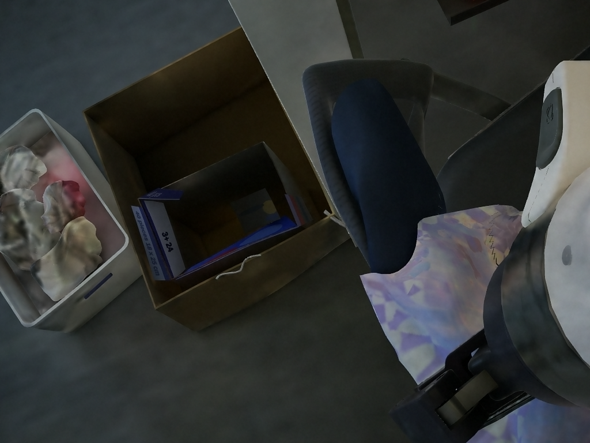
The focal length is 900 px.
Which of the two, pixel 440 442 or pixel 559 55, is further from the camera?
pixel 559 55

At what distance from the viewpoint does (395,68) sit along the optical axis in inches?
30.51

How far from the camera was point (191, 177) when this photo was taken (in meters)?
1.640

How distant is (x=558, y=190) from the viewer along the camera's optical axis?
1.011 feet

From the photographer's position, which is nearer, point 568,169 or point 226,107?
point 568,169

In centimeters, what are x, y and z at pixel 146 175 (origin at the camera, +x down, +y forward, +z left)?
(-10.1, 195.0, 32.3)

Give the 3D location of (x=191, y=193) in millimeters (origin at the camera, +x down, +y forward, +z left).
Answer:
(-53, 1702, 196)

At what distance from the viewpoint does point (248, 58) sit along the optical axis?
71.93 inches

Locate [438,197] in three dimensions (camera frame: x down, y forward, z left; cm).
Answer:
(-1.7, 64.6, -10.3)

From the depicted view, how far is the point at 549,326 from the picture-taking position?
0.955 ft

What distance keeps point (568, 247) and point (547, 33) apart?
102.0 centimetres

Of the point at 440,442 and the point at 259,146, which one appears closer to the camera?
the point at 440,442

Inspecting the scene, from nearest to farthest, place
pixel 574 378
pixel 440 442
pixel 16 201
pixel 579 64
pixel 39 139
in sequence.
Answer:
1. pixel 574 378
2. pixel 579 64
3. pixel 440 442
4. pixel 16 201
5. pixel 39 139

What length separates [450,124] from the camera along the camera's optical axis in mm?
1397

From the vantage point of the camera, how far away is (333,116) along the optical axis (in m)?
0.616

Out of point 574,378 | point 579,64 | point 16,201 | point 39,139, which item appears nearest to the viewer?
point 574,378

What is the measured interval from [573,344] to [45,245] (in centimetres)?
165.1

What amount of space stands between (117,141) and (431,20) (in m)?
0.951

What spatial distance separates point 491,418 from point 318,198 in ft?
4.702

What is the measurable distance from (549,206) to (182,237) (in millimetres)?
1489

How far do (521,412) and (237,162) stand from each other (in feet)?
3.820

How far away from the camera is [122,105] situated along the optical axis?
1.749 meters

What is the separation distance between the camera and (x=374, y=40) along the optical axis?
106.6cm
